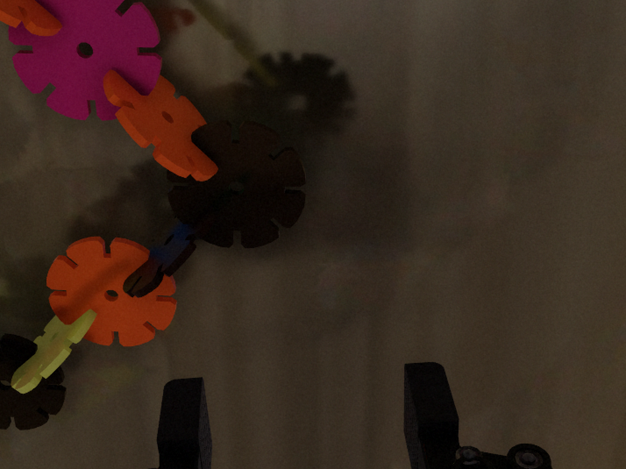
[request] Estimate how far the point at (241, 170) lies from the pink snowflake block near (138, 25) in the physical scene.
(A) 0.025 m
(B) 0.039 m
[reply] B
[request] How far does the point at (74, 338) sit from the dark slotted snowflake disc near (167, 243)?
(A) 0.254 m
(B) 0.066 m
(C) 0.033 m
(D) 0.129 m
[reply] C
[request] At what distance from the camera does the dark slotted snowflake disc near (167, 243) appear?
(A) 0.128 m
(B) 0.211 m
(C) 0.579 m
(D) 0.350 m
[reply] B
